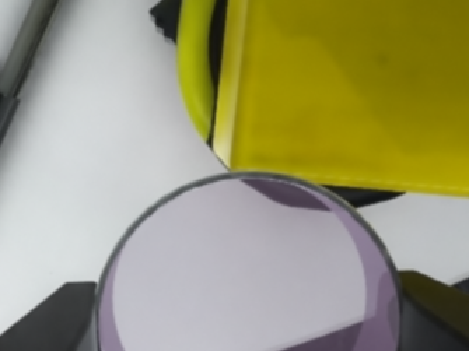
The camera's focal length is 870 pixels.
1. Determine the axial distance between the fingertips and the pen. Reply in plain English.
For the fingertips to be even with the pen, the arm must advance 12.5 cm.
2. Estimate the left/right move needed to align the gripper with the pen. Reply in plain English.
The left/right displacement of the pen relative to the tool tip is 4.3 cm to the left.
